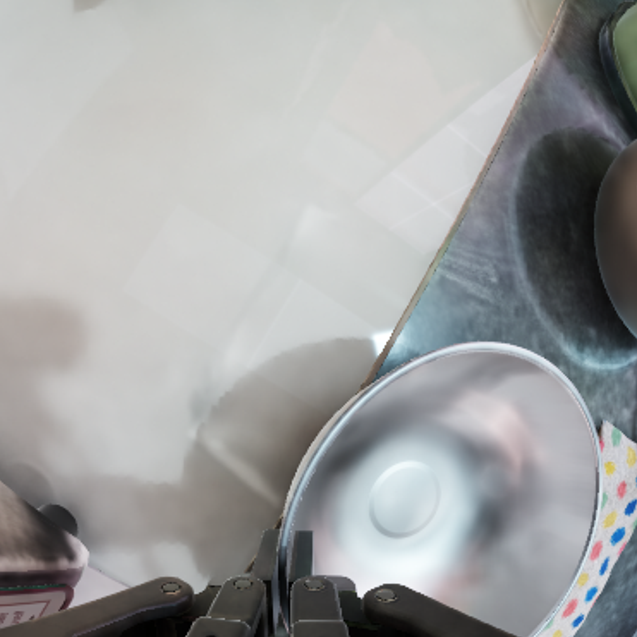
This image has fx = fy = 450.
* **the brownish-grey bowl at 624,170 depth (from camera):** 19.6cm.
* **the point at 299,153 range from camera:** 20.7cm.
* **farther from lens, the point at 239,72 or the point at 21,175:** The point at 239,72.
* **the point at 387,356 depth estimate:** 21.0cm.
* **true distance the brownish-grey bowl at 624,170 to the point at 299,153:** 17.5cm.
